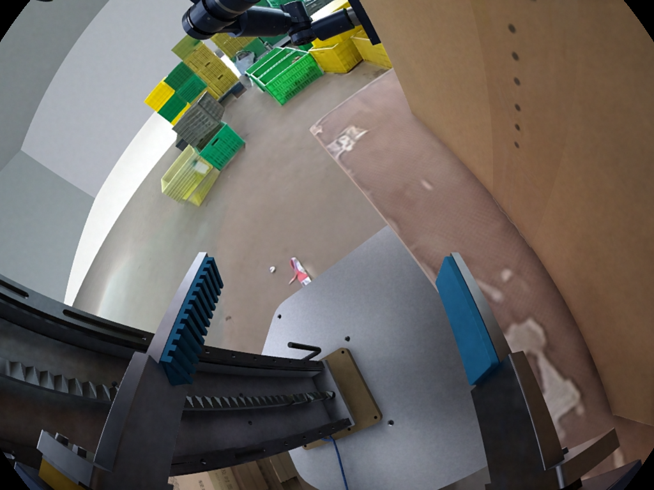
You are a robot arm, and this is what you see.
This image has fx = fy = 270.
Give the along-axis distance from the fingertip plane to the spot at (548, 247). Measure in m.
0.016 meters.
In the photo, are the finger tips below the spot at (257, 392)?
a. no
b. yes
a. no
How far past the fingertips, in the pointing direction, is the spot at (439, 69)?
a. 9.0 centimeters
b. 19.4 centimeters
a. 9.0 centimeters
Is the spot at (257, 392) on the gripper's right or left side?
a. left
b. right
a. left
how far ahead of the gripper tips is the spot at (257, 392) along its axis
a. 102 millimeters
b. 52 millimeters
b. 52 millimeters
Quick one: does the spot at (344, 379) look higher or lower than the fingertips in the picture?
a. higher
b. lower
b. lower
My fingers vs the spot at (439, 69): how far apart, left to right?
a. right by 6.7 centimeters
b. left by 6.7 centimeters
a. right by 6.7 centimeters
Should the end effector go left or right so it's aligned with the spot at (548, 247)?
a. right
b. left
a. right
